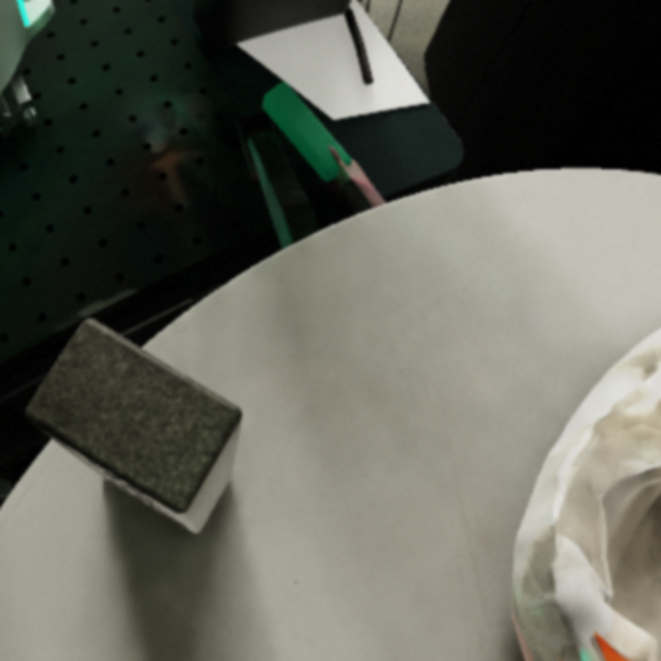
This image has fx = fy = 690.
[request] As seen in the photo, which lies farther from the camera: the dark grey block at x=126, y=423 or the point at x=170, y=301?
[reply] The point at x=170, y=301
[request] For this image, is the camera closer to the point at x=401, y=332 or not, when compared with the point at x=122, y=62? Return a boolean.
[reply] True
[request] Does the camera see the point at x=4, y=337 from a shorter distance than the point at x=130, y=337? Return a boolean.
[reply] True
[request] Which is at less depth: the point at x=485, y=104 or the point at x=583, y=361?
[reply] The point at x=583, y=361
[request] Taking depth into account, what's the distance between the dark grey block at x=126, y=423 and the point at x=170, y=301? Roughly is fine.
[reply] Approximately 10 inches
[request] how far the point at x=4, y=337 from the point at x=583, y=361
Roughly is fine.
[reply] Approximately 13 inches
